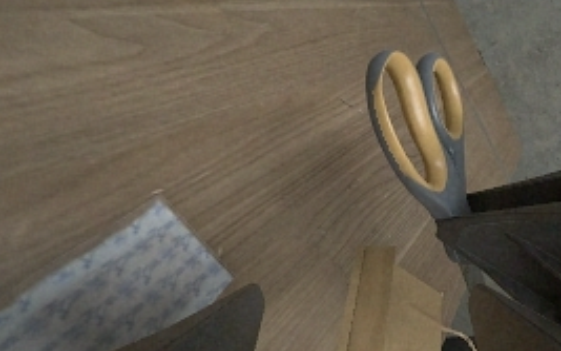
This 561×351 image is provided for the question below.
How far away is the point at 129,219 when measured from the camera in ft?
0.743

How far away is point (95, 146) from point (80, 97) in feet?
0.096

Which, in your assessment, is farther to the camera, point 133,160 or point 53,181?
point 133,160

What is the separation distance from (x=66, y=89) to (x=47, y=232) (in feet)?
0.265

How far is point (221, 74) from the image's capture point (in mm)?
303

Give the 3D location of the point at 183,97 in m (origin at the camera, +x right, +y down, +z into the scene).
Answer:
(-0.059, -0.053, 0.277)

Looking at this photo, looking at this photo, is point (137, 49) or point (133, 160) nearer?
point (133, 160)

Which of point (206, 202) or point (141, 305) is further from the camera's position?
point (206, 202)

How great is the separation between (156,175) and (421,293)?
0.269 m

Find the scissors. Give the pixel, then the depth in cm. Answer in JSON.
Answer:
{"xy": [406, 78], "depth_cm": 15.7}

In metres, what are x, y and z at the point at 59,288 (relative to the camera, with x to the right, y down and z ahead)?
(-0.097, 0.055, 0.199)

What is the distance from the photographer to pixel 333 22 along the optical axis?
1.397 feet

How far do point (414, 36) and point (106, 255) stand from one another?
0.543 meters

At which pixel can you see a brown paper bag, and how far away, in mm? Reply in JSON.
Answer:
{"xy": [377, 301], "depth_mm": 285}

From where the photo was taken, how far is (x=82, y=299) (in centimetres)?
20.1

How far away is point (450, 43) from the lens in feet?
2.186

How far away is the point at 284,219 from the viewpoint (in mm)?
289

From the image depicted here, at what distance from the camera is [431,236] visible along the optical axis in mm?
403

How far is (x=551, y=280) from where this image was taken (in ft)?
0.427
